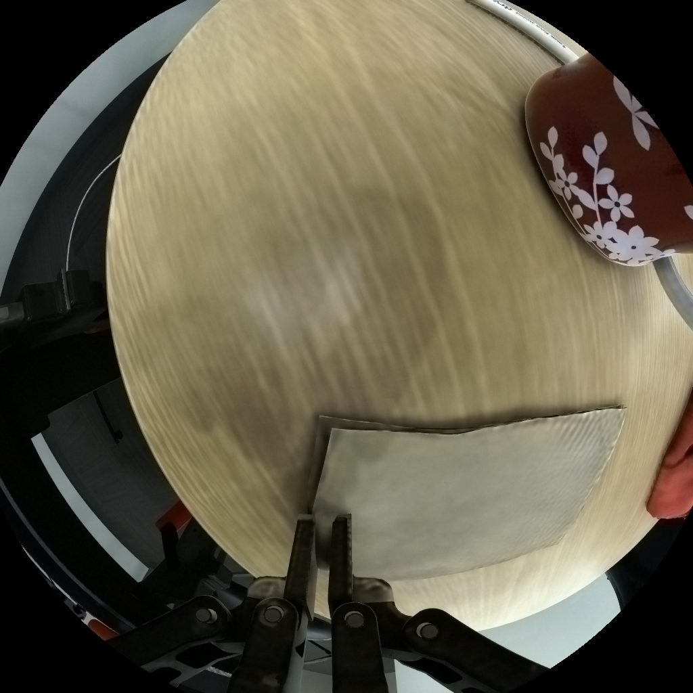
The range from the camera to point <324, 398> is 8.4 cm.
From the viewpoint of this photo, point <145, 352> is 8.1 cm away.
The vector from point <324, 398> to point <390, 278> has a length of 4.3 cm.
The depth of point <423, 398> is 8.4 cm.
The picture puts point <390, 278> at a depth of 7.6 cm.
